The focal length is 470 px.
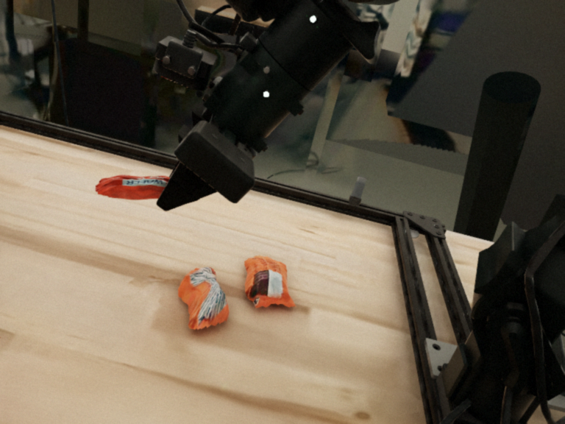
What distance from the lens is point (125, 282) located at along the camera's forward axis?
495 mm

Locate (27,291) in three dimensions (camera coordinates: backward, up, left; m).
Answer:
(-0.453, -0.077, 0.247)

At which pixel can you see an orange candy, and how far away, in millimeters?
(197, 280), 492 millimeters

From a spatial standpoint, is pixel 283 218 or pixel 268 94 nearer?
pixel 268 94

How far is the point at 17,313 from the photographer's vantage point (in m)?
0.428

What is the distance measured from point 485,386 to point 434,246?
1.071 feet

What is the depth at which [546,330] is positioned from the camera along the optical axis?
0.324m

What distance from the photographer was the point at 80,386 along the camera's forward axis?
378mm

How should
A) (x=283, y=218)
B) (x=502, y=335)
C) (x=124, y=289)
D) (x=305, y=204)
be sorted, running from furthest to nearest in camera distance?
(x=305, y=204), (x=283, y=218), (x=124, y=289), (x=502, y=335)

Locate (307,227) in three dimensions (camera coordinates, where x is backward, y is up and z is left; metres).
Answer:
(-0.676, -0.023, -0.036)

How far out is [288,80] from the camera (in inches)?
13.45

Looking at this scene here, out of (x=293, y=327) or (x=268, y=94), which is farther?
(x=293, y=327)

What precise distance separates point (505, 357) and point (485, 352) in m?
0.013

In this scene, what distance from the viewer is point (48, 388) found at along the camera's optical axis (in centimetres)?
37.1

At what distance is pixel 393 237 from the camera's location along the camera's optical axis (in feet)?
2.312

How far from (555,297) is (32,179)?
0.616m

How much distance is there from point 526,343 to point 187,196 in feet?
0.897

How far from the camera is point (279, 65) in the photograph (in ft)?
1.115
